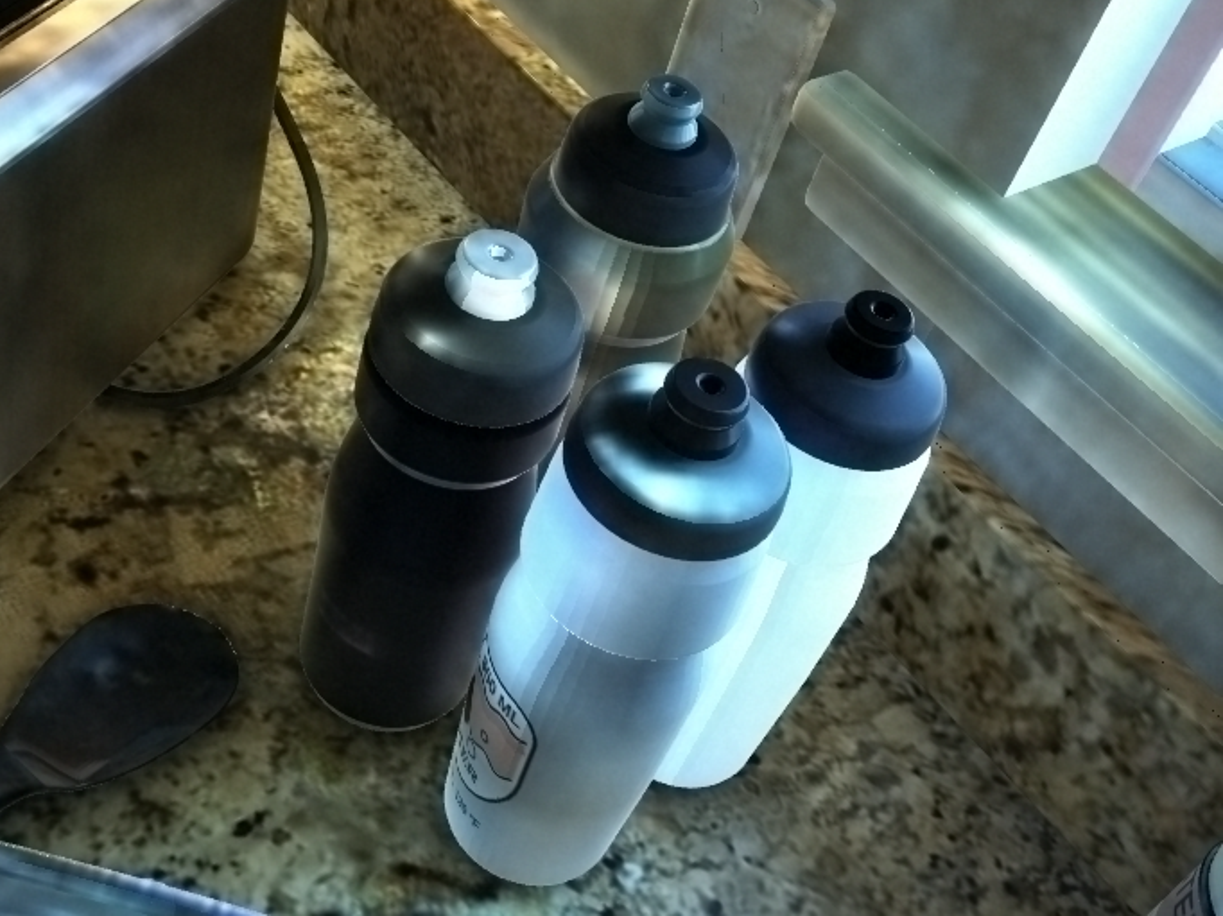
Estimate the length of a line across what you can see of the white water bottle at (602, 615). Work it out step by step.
Physical size ≈ 7.3 cm
Edge pixels: (507, 575), (713, 663)
Size in the image = √((713 − 507)² + (663 − 575)²) = 224 px
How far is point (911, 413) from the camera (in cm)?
51.9
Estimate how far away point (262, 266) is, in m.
0.815
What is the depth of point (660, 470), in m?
0.467
